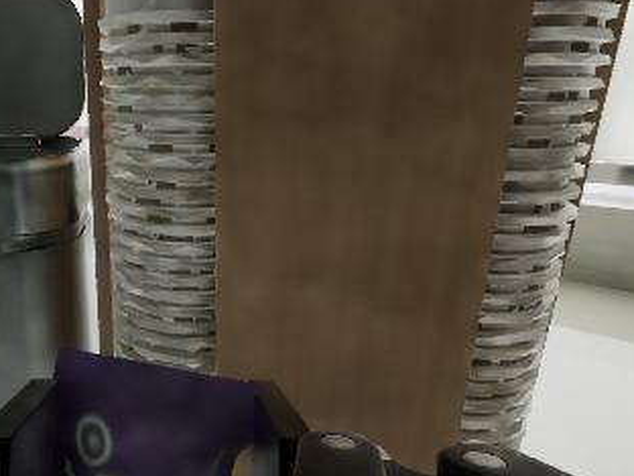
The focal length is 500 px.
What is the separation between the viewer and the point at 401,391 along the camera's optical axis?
203mm

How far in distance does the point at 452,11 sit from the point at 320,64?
4.0 centimetres

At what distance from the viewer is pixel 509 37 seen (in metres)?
0.17

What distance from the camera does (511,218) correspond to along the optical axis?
0.684ft

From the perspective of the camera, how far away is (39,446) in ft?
0.29

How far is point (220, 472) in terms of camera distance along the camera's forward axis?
10.7 cm

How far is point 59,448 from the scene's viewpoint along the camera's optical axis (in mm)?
97

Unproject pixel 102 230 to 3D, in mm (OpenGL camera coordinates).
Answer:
(-108, 3, -225)

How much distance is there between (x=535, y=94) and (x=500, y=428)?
0.13 meters

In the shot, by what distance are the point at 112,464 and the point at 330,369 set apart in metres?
0.11

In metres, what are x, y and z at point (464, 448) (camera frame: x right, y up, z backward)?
(0.019, -0.031, -0.082)

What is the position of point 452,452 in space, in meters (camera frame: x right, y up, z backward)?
(0.017, -0.031, -0.080)

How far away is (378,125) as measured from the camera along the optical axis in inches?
6.73

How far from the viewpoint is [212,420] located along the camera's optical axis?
4.11 inches

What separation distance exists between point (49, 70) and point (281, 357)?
0.29 meters

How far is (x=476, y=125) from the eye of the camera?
0.18 m
